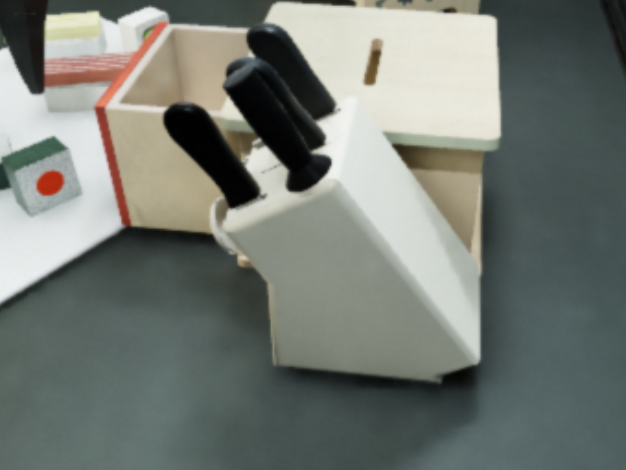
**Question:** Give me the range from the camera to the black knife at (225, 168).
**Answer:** 352 mm

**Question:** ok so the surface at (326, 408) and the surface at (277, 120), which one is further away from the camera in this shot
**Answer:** the surface at (326, 408)

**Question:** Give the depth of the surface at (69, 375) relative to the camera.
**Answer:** 431 mm

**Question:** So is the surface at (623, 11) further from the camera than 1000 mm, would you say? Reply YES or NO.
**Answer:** NO

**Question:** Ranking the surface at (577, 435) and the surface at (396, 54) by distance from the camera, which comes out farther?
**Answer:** the surface at (396, 54)

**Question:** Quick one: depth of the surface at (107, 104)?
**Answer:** 455 mm

